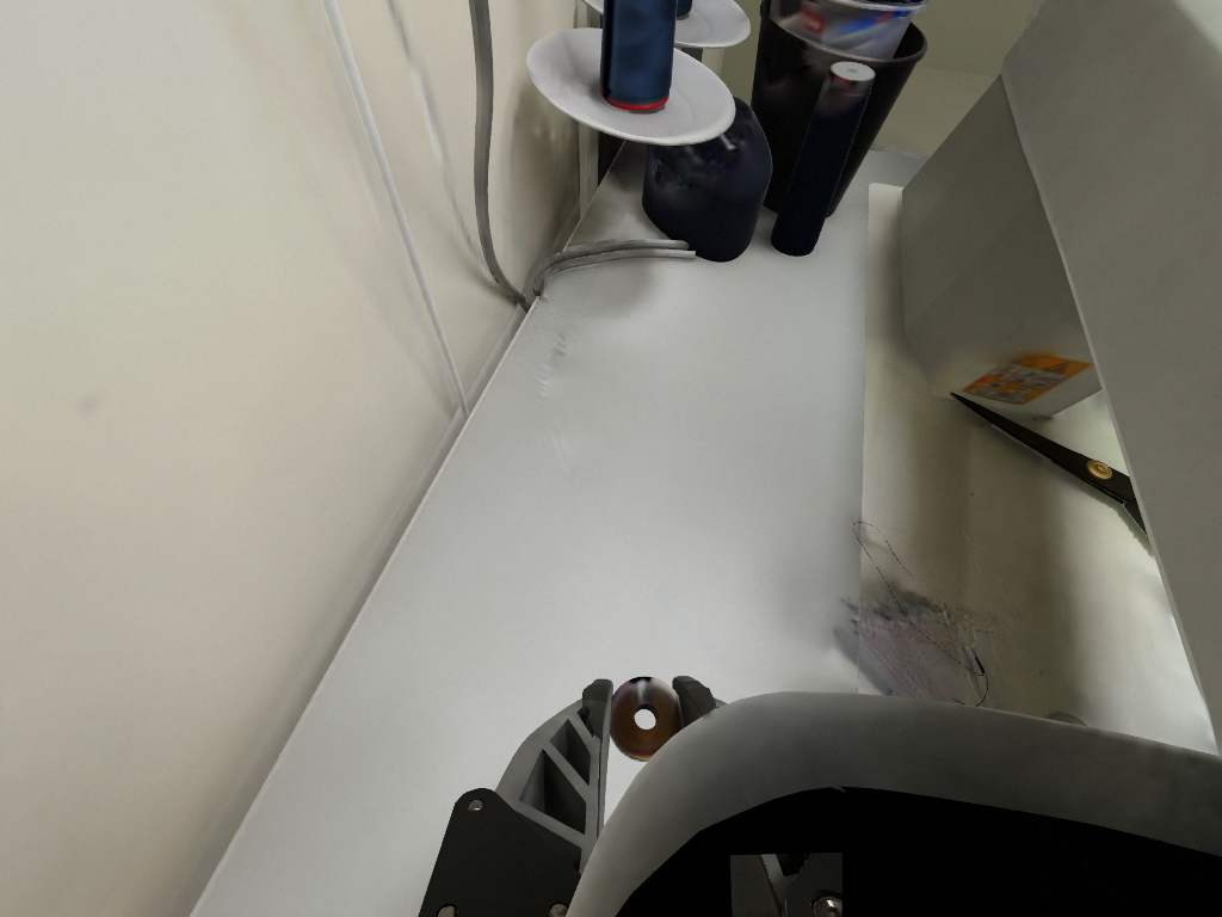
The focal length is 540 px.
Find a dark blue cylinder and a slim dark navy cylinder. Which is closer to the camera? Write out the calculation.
Dark blue cylinder: at (647, 44), depth ≈ 30.8 cm
Slim dark navy cylinder: at (804, 226), depth ≈ 44.7 cm
Compare the depths: 30.8 < 44.7
Closer to the camera: dark blue cylinder
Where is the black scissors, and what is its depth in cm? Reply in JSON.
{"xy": [1121, 481], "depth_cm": 33.7}
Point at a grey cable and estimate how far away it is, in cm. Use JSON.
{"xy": [541, 269], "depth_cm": 43.9}
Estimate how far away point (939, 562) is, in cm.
31.4
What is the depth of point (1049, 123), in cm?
29.2
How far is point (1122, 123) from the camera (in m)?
0.234
